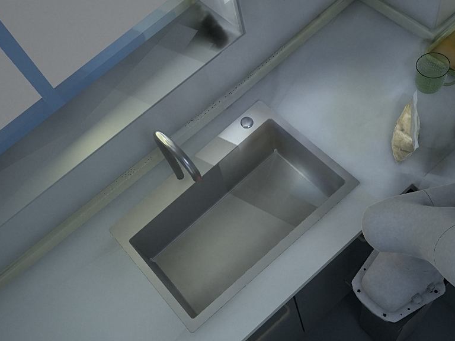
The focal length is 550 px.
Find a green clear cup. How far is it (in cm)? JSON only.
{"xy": [438, 63], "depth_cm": 153.0}
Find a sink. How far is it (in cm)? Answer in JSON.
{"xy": [195, 224], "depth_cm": 178.1}
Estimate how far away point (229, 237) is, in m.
1.73
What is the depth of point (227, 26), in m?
1.56
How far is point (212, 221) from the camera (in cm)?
176.8
